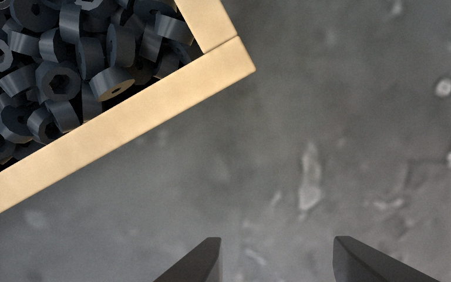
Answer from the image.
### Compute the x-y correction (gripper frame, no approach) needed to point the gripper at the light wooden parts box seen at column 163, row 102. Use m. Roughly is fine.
Go 0.03 m to the left and 0.04 m up.

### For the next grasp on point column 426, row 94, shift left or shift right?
Going by the photo, right.

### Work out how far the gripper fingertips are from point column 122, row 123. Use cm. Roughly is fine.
My estimate: 6 cm.

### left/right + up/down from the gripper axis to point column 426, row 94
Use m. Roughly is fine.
To line the gripper up with point column 426, row 94 in its own frame, it should move 0.08 m to the right and 0.04 m up.

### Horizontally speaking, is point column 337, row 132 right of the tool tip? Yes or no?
Yes

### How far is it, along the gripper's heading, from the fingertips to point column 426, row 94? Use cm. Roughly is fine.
Roughly 9 cm ahead of the tips.

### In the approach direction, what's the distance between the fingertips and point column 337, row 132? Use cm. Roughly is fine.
About 9 cm, forward only.

